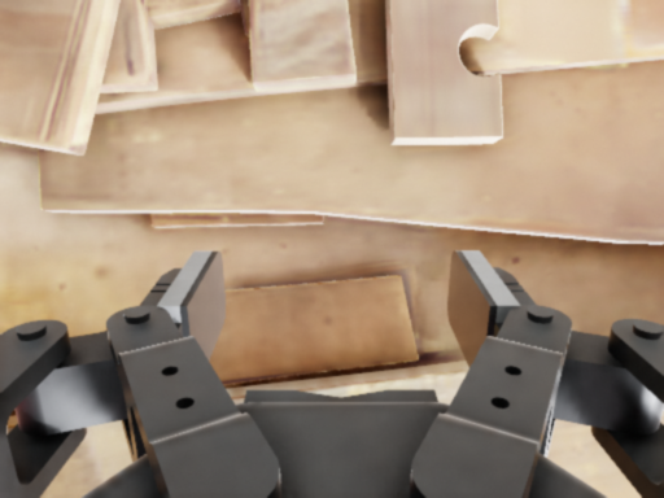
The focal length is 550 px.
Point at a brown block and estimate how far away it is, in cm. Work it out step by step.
Position in the image: (308, 340)
Edges: (304, 284), (315, 373)
Apparent size = √((315 − 304)² + (373 − 284)²) = 90 px
Physical size ≈ 4.0 cm
Distance from the camera = focal length × physical size / apparent size = 550 × 4.0 / 90 = 24.4 cm
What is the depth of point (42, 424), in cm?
10.4
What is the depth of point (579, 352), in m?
0.11
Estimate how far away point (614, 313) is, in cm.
25.8
